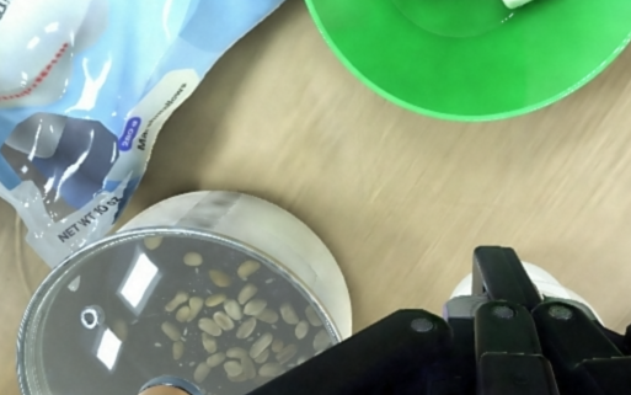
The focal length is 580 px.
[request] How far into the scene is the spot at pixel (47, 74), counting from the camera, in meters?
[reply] 0.267 m
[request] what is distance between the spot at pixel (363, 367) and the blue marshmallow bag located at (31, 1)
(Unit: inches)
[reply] 9.0 in
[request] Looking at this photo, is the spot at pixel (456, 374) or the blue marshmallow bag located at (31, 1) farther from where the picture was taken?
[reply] the blue marshmallow bag located at (31, 1)
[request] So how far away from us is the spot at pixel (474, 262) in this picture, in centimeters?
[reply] 16.0 cm
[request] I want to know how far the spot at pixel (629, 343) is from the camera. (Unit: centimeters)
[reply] 11.2 cm
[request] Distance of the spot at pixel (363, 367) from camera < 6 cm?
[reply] no
